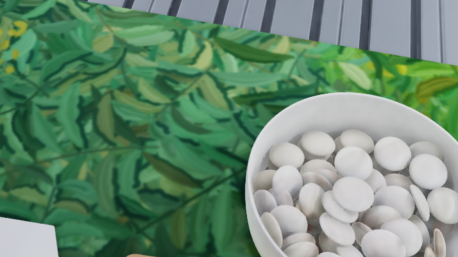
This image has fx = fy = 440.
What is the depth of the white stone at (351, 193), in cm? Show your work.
Physical span: about 2.1 cm
Edges: (334, 184), (371, 203)
Span in the image = sqrt((371 - 334)^2 + (203 - 184)^2) = 42 px
Depth = focal length * physical span / span in the image = 440 * 2.1 / 42 = 22.0 cm
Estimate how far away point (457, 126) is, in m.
0.315
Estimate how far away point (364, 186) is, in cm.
23.8
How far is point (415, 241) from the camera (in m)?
0.233
